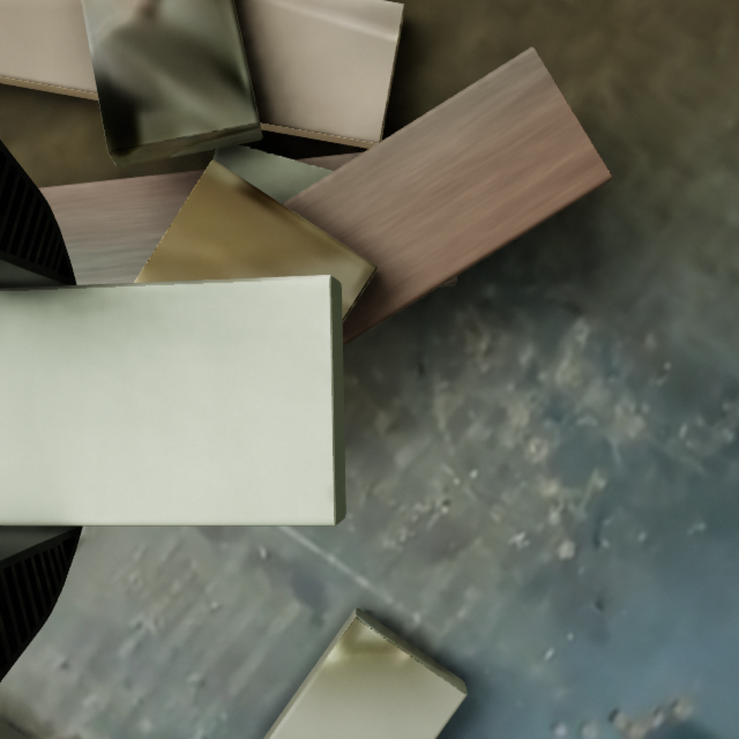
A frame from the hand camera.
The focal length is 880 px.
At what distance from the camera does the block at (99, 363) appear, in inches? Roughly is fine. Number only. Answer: 7
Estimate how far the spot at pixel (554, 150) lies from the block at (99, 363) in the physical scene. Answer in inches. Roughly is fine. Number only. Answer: 6
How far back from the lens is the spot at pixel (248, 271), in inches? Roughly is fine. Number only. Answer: 10
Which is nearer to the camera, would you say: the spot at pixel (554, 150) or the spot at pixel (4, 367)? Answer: spot at pixel (4, 367)
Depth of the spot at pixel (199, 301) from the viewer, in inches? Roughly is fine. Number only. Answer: 7
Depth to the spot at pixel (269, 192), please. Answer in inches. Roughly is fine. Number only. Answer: 11
